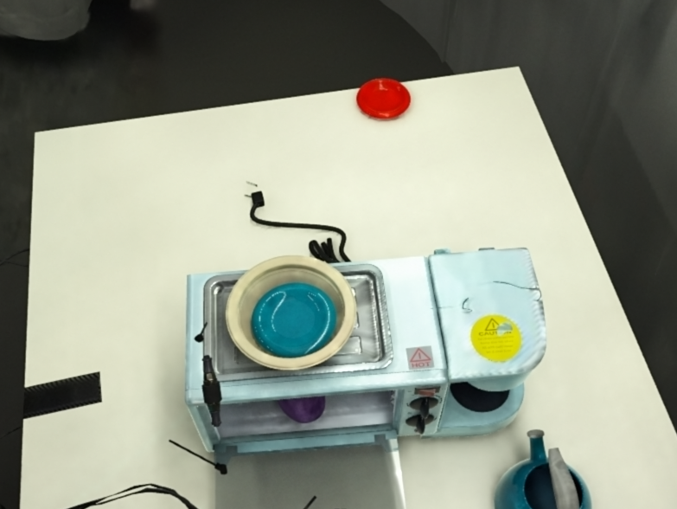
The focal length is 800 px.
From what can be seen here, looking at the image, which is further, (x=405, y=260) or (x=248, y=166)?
(x=248, y=166)

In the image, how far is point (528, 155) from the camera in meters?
1.399

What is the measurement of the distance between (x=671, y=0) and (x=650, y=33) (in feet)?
0.300

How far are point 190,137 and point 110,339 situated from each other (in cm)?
41.6

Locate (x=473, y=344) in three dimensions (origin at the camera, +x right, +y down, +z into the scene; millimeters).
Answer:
(163, 108, 965)

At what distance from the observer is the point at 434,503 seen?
3.501ft

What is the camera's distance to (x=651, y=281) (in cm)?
160.9

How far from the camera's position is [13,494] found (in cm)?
184.9

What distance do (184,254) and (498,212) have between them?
20.60 inches

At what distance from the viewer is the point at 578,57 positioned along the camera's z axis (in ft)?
5.932

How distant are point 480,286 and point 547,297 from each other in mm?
274

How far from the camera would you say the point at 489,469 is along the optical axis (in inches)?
42.99

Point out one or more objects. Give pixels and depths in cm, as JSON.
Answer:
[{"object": "teal plate", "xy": [279, 316], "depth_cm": 98.9}, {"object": "teal kettle", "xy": [546, 507], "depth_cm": 106.1}, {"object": "red plate", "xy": [373, 100], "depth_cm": 147.1}]

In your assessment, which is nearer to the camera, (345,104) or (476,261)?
(476,261)

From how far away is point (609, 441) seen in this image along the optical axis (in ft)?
3.649

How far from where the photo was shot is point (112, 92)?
256.5 cm

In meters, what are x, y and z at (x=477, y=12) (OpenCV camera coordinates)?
(0.404, -0.702, 2.327)

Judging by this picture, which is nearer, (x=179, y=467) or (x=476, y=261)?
(x=476, y=261)
